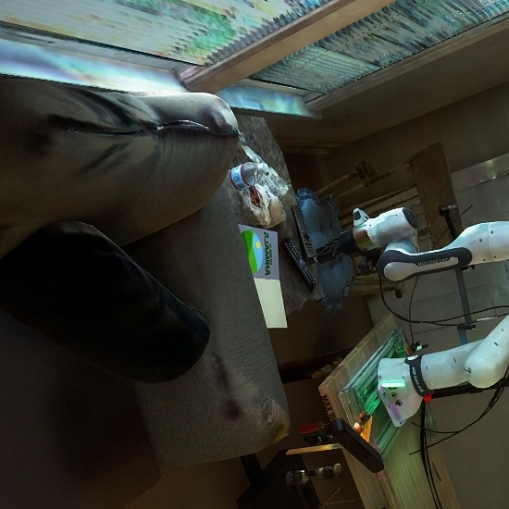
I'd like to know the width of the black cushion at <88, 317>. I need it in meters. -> around 0.24 metres
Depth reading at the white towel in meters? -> around 1.90 metres
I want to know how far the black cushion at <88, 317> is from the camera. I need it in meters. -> around 1.20 metres
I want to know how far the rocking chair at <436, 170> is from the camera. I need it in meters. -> around 2.64 metres
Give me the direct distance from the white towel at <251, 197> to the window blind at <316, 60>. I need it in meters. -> around 0.51 metres
